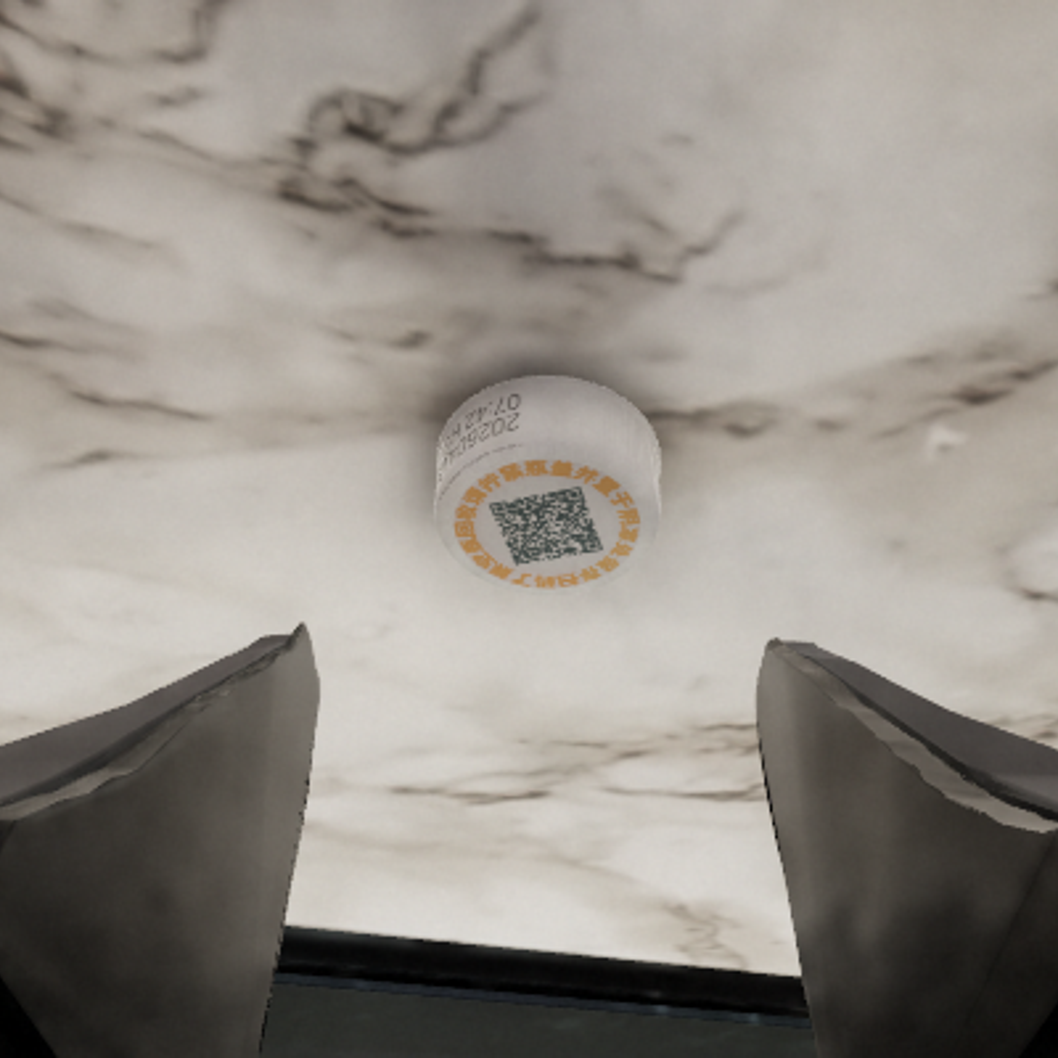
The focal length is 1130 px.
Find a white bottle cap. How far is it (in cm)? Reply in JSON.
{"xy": [535, 488], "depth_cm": 14.2}
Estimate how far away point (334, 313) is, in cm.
13.9
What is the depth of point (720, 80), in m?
0.117
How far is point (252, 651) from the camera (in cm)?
12.0
